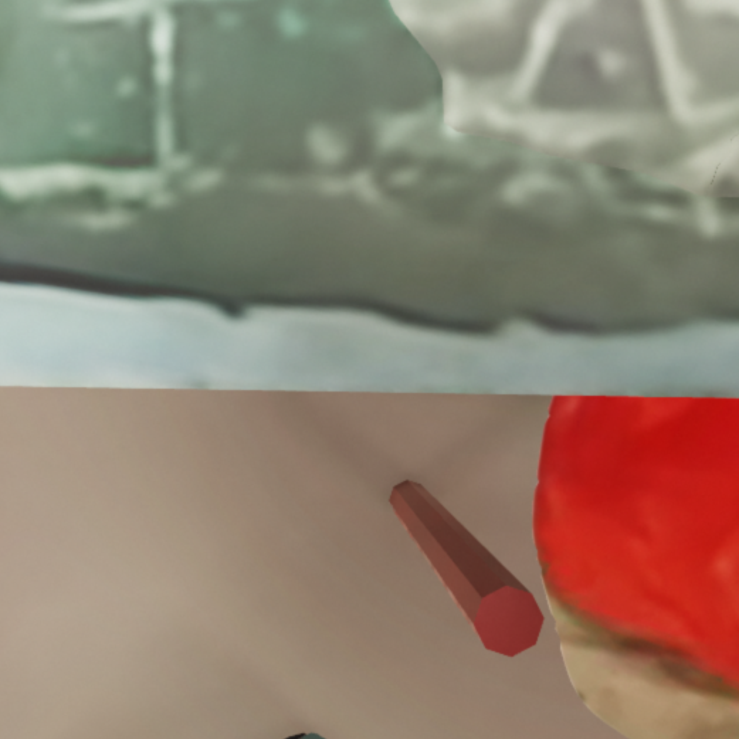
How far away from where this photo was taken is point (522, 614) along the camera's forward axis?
1.771 feet

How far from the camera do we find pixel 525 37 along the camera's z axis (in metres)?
0.21

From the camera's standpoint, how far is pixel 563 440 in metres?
0.45

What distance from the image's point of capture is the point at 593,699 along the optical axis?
0.44 metres

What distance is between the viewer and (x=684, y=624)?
16.76 inches

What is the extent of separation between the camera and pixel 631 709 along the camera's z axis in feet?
1.43

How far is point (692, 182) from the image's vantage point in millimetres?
208

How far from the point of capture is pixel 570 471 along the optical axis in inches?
17.65

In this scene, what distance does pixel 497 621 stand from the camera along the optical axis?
1.769 feet
